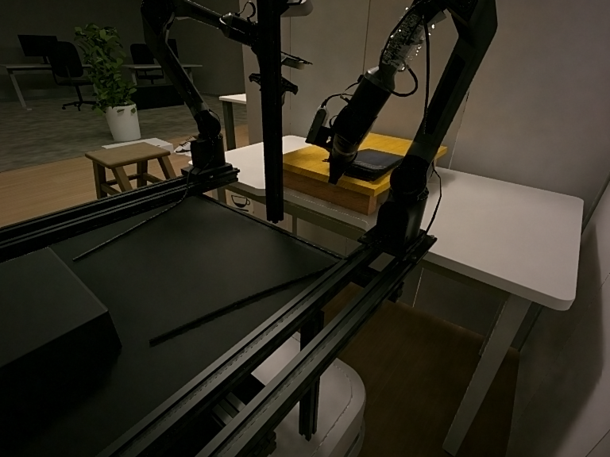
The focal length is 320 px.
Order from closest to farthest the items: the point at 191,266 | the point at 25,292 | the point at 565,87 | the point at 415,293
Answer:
the point at 25,292, the point at 191,266, the point at 565,87, the point at 415,293

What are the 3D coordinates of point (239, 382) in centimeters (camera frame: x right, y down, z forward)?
(-8.2, 19.3, 39.6)

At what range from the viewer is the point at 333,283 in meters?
0.525

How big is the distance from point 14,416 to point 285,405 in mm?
302

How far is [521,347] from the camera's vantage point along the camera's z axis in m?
1.293

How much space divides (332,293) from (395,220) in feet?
0.575

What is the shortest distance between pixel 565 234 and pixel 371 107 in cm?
60.1

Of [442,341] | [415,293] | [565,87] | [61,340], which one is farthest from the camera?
[415,293]

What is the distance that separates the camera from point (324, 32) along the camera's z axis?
1286mm

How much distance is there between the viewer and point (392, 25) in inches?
43.96

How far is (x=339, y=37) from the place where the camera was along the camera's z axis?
1.252 m

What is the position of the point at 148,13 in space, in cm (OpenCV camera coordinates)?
(-35.9, -49.4, 72.5)

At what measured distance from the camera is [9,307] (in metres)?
0.401

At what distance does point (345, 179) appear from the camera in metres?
0.810

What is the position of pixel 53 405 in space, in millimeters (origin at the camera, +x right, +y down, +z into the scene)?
(-289, 204, 363)

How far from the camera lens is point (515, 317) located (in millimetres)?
680

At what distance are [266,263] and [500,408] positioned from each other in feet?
3.476

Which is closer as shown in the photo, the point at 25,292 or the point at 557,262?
the point at 25,292

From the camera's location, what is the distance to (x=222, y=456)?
0.984 feet

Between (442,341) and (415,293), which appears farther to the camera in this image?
(415,293)

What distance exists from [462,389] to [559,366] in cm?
44.9

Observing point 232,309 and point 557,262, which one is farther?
point 557,262

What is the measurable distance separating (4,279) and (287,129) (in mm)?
1349
